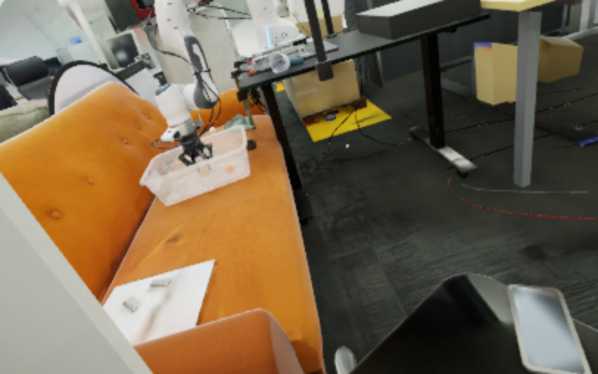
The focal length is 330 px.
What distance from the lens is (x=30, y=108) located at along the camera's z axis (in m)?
1.344

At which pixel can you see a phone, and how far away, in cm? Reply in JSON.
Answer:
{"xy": [557, 334], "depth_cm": 51.9}

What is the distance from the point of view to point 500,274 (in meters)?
1.166

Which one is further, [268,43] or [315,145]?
[315,145]

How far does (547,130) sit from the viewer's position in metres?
1.782

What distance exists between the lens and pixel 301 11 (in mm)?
2296

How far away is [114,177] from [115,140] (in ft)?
0.734

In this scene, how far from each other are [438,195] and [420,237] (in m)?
0.303

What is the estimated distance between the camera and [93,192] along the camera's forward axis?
1.077 m

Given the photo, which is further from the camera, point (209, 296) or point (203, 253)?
point (203, 253)

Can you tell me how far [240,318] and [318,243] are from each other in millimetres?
999

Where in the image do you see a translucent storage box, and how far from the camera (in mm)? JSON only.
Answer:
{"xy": [189, 181], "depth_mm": 1180}

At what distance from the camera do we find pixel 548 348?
0.508m

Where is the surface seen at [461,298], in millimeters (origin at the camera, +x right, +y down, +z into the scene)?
(283, 191, 614)

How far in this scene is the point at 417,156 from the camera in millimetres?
1920

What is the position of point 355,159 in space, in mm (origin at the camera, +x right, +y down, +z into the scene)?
(345, -182, 2070)

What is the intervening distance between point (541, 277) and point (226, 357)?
3.542 ft

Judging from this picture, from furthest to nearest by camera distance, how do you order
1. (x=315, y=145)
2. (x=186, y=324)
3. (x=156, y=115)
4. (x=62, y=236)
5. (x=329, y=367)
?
(x=315, y=145) > (x=156, y=115) > (x=329, y=367) > (x=62, y=236) > (x=186, y=324)

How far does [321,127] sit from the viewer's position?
2.669 meters
